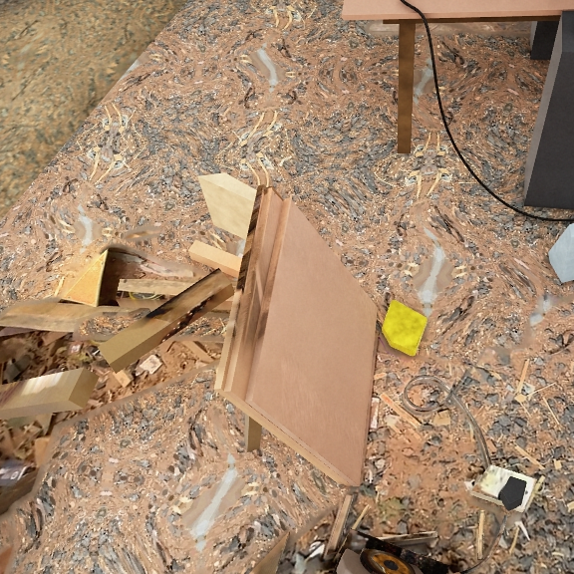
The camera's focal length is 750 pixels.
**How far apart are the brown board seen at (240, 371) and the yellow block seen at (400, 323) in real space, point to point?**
0.64 m

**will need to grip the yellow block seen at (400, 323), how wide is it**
0.10 m

